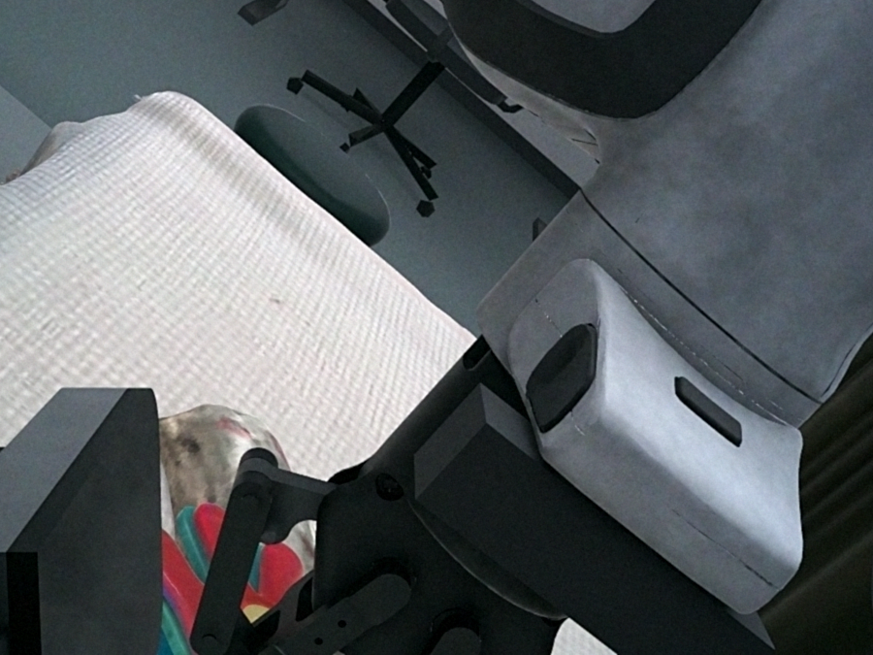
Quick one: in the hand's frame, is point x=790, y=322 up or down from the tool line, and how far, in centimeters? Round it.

3 centimeters down

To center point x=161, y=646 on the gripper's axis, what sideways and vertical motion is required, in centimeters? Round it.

8 centimeters to the left, 17 centimeters down

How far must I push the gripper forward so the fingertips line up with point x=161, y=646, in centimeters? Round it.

34 centimeters

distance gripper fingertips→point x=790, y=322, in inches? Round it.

9 inches

